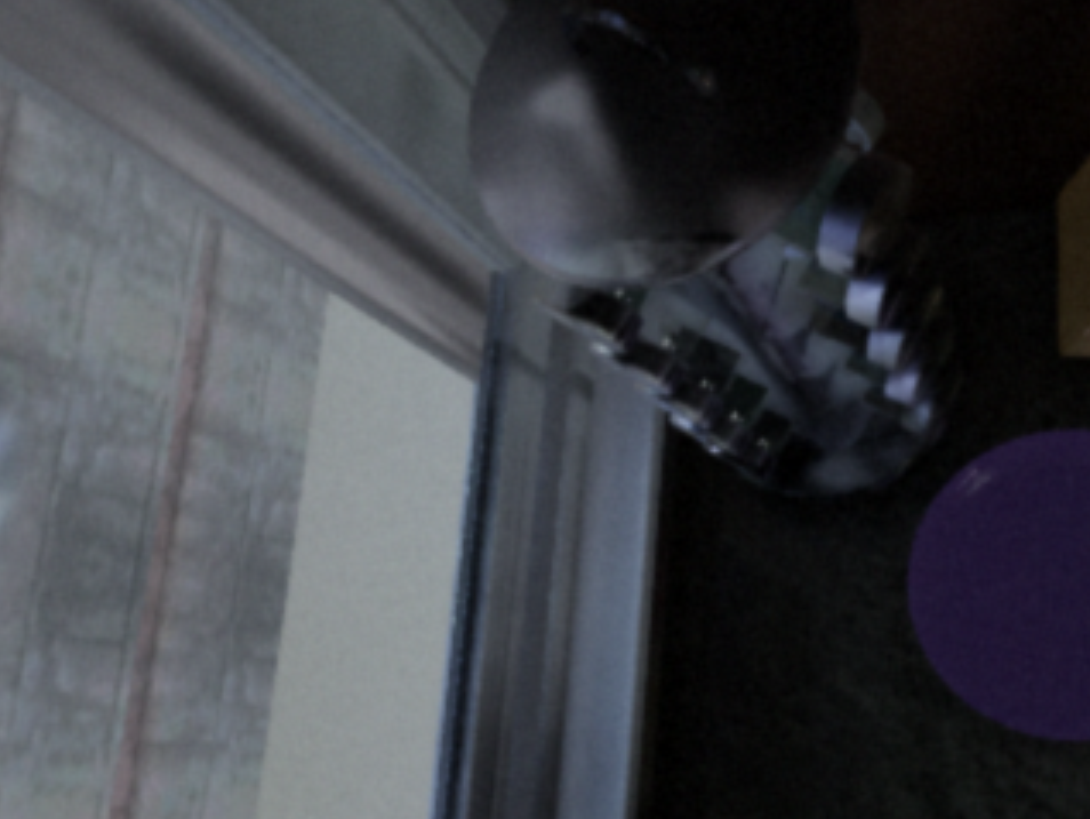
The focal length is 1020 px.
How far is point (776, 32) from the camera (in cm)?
37.4
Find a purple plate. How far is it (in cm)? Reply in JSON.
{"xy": [1050, 532], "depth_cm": 62.7}
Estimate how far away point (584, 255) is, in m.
0.389
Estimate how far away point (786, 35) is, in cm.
37.3
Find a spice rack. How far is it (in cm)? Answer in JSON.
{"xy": [646, 66], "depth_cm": 38.7}
